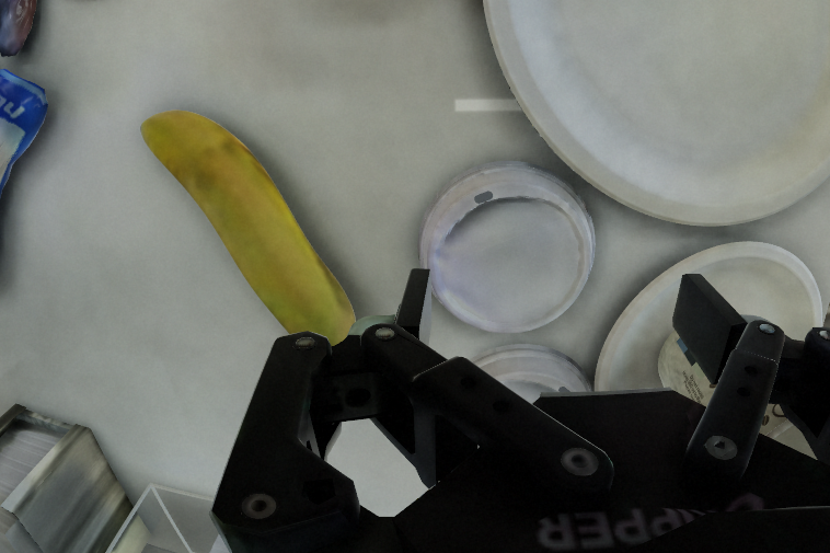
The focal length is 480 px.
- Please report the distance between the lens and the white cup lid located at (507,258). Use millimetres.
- It's 222 mm away.
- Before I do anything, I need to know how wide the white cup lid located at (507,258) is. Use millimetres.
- Best guess: 83 mm.
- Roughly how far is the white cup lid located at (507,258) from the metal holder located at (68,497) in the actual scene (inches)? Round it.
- 15 in
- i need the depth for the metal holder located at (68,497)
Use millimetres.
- The metal holder located at (68,497) sits about 226 mm away.
